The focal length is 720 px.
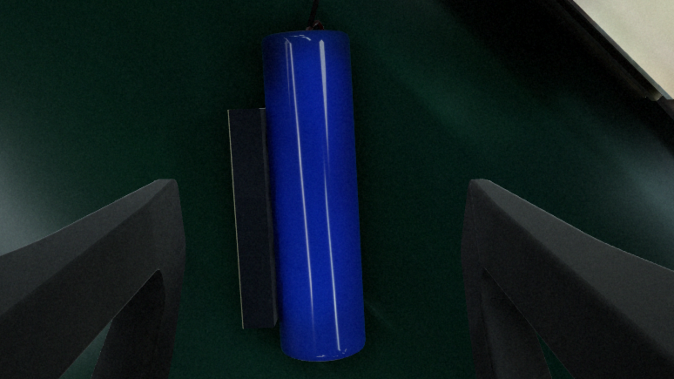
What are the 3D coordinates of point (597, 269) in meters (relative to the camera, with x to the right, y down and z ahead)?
(0.024, 0.007, 0.066)

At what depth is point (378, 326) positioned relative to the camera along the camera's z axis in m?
0.17

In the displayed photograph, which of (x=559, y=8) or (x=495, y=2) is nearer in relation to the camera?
(x=559, y=8)

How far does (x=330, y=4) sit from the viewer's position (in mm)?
159

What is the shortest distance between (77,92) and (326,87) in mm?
58

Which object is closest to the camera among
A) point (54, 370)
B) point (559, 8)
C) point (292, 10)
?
point (54, 370)

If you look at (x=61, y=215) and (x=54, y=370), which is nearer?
(x=54, y=370)

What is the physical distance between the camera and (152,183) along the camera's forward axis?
10.3 cm

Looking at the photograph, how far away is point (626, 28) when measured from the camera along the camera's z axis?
0.423 ft

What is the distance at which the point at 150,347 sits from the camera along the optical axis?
9.5cm

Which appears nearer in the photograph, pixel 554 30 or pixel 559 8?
pixel 559 8

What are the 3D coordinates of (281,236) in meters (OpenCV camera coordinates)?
(-0.011, 0.010, 0.148)

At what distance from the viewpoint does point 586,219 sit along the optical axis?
0.17m

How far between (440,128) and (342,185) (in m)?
0.03

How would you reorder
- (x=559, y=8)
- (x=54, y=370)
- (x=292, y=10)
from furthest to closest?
1. (x=292, y=10)
2. (x=559, y=8)
3. (x=54, y=370)

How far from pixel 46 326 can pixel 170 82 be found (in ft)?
0.34

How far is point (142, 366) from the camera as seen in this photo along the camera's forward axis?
0.09 m

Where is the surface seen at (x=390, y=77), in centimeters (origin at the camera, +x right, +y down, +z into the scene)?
(1.2, -2.5, 16.1)

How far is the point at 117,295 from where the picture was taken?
0.264 ft

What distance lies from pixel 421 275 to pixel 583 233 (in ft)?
0.29

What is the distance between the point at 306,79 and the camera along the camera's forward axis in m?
0.14
